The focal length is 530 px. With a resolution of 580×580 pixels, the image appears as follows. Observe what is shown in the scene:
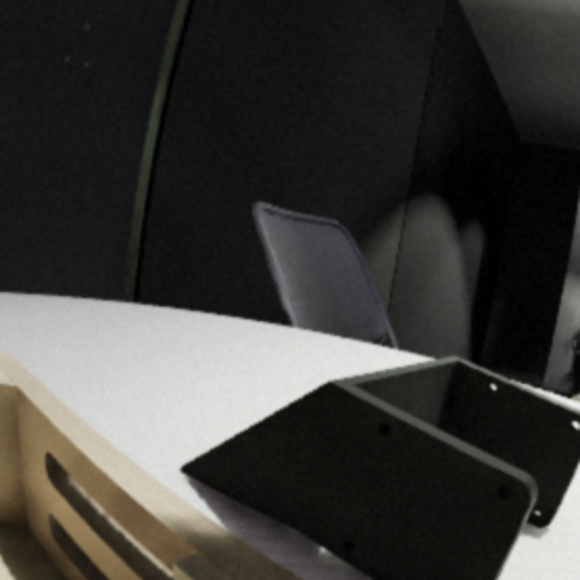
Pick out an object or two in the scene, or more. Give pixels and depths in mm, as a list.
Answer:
- chair (311,263): 846 mm

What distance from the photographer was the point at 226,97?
128.3cm

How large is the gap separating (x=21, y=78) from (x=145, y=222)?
25.13 inches

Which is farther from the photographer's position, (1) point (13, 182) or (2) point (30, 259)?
(2) point (30, 259)

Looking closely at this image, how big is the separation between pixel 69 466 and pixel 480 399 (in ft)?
0.535

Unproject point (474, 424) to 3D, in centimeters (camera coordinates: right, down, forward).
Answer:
(7.8, 5.8, 21.1)

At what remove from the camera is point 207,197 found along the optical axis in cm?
131.3

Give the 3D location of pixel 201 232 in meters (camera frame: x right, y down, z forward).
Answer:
(-0.225, -0.143, 1.321)

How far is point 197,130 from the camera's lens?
4.018ft

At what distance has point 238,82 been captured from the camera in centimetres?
130.9

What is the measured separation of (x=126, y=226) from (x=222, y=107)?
40.0 cm

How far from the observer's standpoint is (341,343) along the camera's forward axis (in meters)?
0.536

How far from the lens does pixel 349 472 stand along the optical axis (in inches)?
6.07

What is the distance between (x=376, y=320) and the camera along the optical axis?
1.028m

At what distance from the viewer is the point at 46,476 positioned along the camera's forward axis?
0.435ft

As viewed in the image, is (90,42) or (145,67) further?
(145,67)

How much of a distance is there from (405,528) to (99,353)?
296mm
